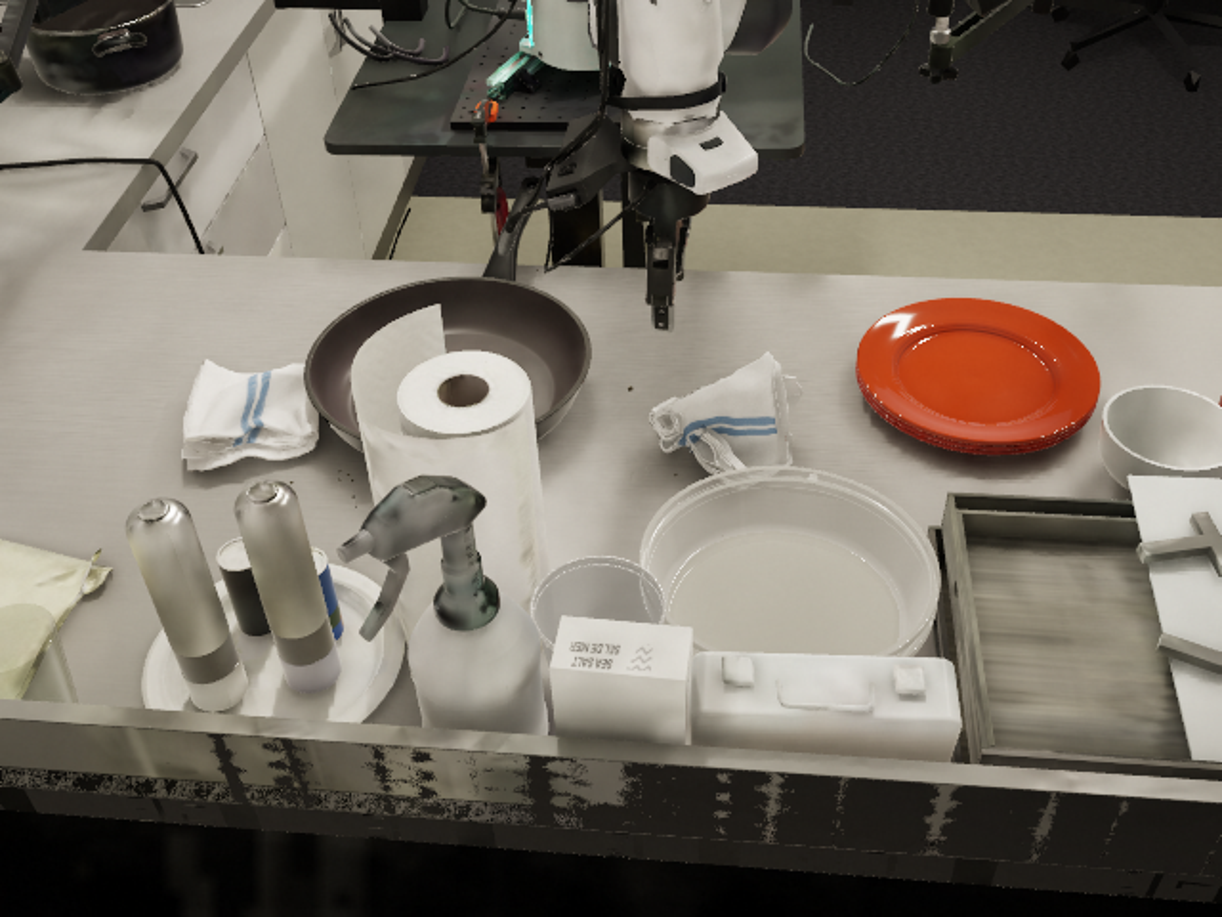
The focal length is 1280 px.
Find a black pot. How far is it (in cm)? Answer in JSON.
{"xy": [92, 58], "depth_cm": 198.5}
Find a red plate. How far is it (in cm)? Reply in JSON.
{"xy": [948, 346], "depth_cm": 145.5}
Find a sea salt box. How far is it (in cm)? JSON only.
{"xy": [648, 696], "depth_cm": 94.0}
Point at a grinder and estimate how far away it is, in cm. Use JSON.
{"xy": [298, 579], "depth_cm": 104.4}
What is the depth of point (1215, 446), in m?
1.29
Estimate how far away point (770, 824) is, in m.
1.02
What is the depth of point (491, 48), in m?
1.77
